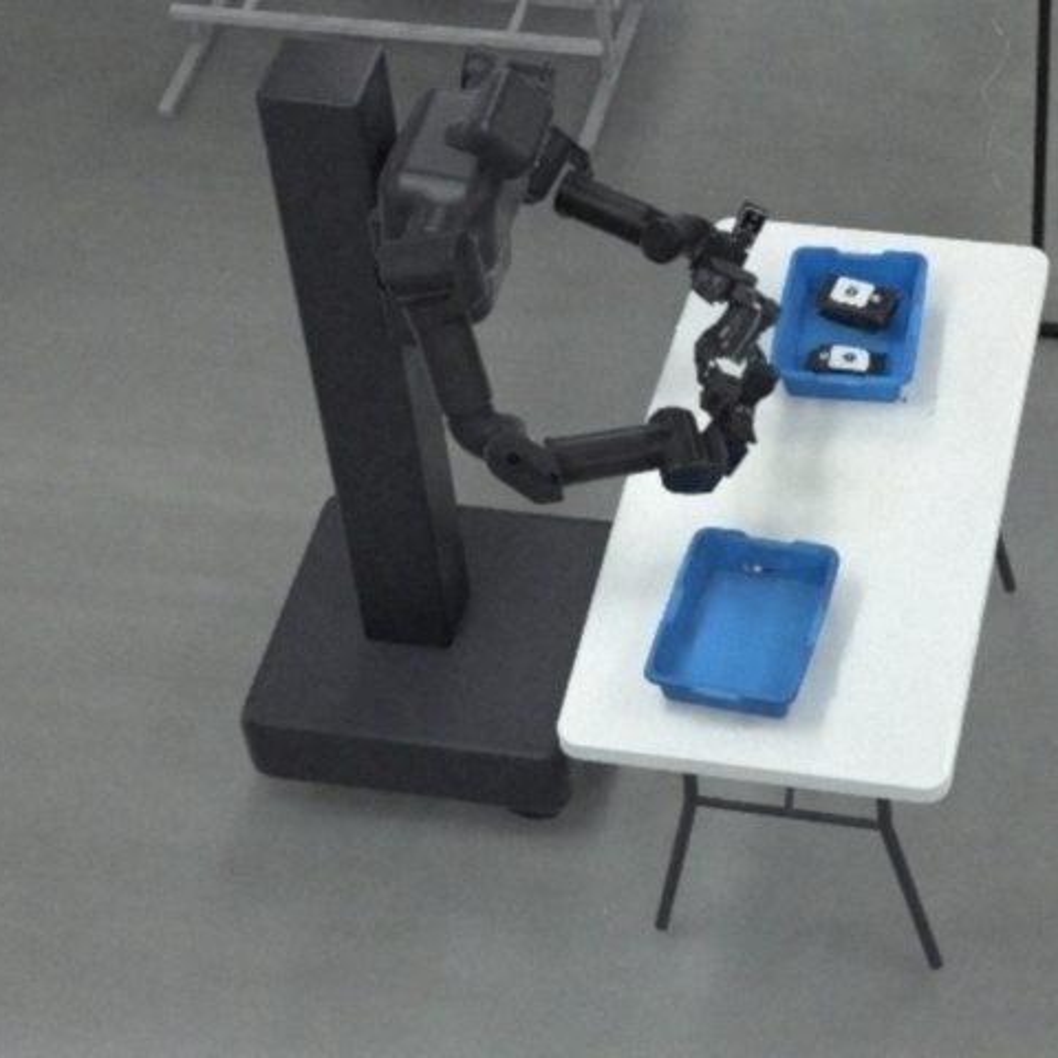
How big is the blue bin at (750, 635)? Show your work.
True size ≈ 24.5 cm
Edge pixels: (670, 596), (815, 644)
Size in pixels = √((815 - 670)² + (644 - 596)²) = 153 px
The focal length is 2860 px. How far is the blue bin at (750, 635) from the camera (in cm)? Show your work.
Distance = focal length · true size / size in pixels = 2860 · 24.5 / 153 = 458.0 cm
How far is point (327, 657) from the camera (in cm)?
508.6
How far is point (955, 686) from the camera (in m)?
4.350
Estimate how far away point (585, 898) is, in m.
5.027
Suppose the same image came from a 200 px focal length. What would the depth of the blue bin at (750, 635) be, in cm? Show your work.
Distance = focal length · true size / size in pixels = 200 · 24.5 / 153 = 32.0 cm
